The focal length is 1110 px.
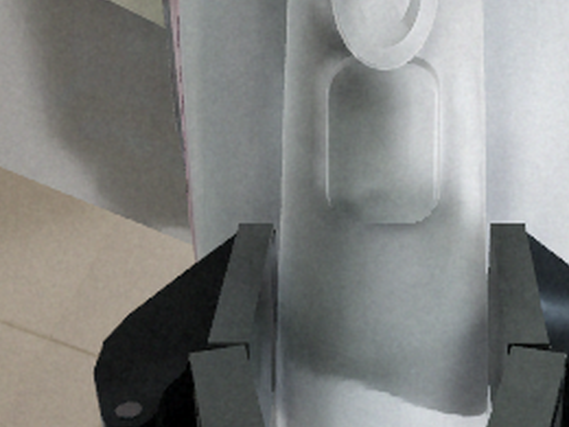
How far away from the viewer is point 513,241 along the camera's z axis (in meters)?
0.185

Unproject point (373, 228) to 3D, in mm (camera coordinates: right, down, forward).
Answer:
(13, 2, 157)

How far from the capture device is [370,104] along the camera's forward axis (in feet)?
0.474

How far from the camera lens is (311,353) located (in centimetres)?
17.3

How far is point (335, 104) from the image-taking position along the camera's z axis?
14.5 cm

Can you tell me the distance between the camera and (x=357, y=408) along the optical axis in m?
0.179

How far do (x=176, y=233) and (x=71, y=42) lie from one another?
0.069 m

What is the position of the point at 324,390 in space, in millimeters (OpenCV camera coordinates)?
(7, 28, 177)

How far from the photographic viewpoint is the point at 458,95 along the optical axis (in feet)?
0.482

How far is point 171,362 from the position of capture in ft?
0.533

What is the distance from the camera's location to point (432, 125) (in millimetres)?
145

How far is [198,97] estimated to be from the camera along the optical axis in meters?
0.218

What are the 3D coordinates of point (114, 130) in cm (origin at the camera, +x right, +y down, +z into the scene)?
(-4.7, -2.3, 31.5)
